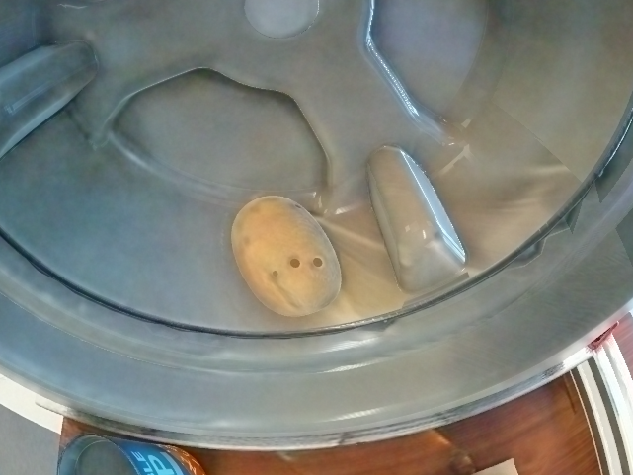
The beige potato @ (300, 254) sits 0.109 m from the camera.
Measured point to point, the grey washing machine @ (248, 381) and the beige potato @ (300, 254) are 0.064 m apart.
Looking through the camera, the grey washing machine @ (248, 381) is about 0.116 m away.
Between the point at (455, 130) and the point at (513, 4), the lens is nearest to the point at (513, 4).
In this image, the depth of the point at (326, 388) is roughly 0.116 m.
